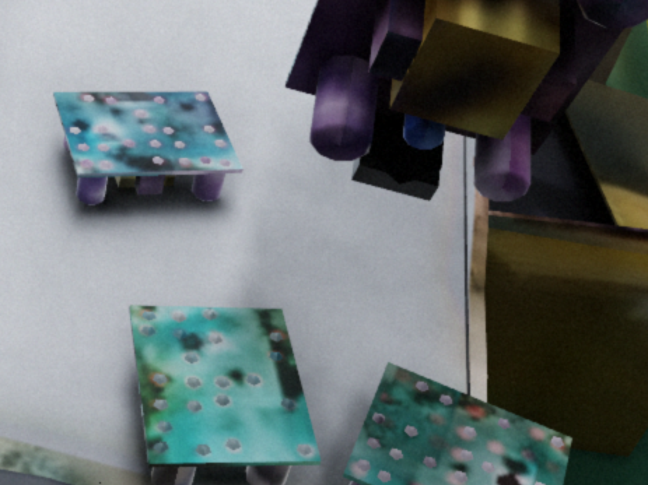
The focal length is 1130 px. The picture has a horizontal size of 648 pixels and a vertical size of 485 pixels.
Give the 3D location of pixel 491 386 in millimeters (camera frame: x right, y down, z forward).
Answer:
(194, 167, 1317)

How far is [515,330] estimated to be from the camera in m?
1.258

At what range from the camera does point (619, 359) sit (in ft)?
4.243

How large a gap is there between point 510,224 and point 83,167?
0.855m

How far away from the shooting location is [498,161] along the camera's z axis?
16.8 centimetres

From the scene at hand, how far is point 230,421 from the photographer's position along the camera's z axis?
0.907ft

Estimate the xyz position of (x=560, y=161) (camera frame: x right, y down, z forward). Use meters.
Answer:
(0.285, -0.098, 1.385)

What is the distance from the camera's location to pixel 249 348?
0.297 metres

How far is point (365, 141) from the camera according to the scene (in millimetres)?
165

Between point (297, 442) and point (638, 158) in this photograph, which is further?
point (638, 158)

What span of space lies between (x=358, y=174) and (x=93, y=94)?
0.206 meters

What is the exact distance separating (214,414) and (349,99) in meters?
0.132

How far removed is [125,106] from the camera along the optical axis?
36.5cm

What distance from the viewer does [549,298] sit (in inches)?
48.31

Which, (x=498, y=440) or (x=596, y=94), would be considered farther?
(x=596, y=94)

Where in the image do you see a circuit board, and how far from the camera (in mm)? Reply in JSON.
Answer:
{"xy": [500, 481], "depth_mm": 284}

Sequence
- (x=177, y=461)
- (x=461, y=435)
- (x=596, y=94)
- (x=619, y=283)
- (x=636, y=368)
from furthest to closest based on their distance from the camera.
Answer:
(x=596, y=94) → (x=636, y=368) → (x=619, y=283) → (x=461, y=435) → (x=177, y=461)

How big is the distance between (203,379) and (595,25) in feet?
0.507
